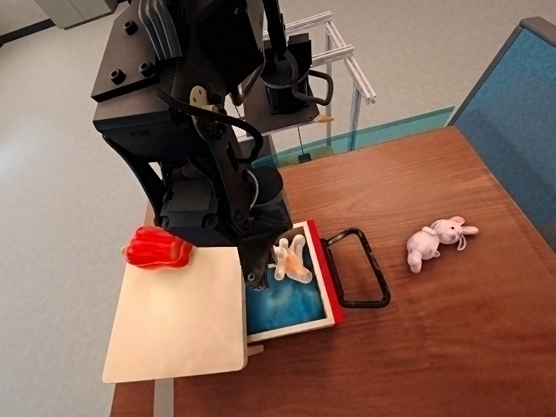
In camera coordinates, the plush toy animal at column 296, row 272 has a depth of 267 mm.
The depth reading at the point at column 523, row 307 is 263 mm.
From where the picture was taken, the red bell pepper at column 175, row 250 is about 233 mm away.
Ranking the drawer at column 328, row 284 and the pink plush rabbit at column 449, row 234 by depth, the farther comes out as the pink plush rabbit.
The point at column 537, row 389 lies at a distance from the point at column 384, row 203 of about 252 mm.
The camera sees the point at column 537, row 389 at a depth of 230 mm.
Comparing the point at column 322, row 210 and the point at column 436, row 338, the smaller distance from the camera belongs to the point at column 436, row 338.
